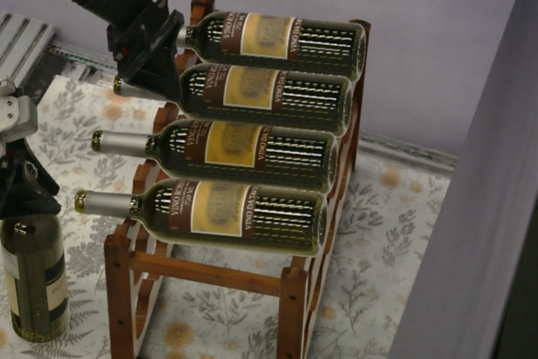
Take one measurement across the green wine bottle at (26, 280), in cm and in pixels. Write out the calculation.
Actual size ≈ 7.4 cm
Opposite edges: (5, 283), (66, 276)
Size in pixels = √((66 − 5)² + (283 − 276)²) = 61 px
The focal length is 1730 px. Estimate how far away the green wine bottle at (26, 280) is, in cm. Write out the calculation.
Distance from the camera = focal length × actual size / size in pixels = 1730 × 7.4 / 61 = 209.9 cm
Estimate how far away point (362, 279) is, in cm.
227.5
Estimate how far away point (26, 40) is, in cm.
257.0
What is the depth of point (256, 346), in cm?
220.1
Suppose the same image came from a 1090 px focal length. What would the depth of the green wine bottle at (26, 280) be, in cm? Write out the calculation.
Distance from the camera = focal length × actual size / size in pixels = 1090 × 7.4 / 61 = 132.2 cm
